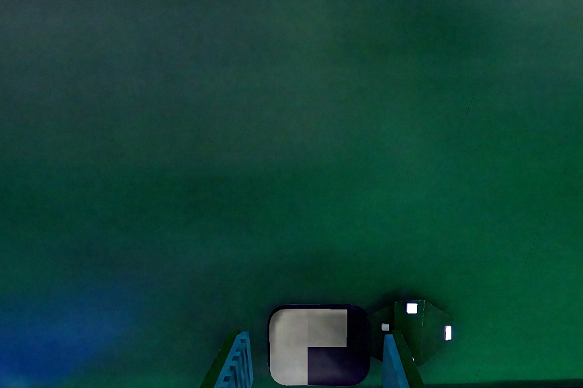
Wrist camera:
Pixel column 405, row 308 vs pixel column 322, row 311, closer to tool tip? pixel column 322, row 311
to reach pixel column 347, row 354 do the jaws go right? yep
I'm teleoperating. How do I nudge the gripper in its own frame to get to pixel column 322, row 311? right by 0.2 centimeters; up by 1.4 centimeters; forward by 1.0 centimeters
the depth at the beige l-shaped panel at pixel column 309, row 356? 11.6 centimeters
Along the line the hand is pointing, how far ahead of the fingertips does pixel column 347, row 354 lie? 0.6 centimeters
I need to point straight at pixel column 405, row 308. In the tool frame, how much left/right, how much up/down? right by 3.7 centimeters; up by 1.8 centimeters
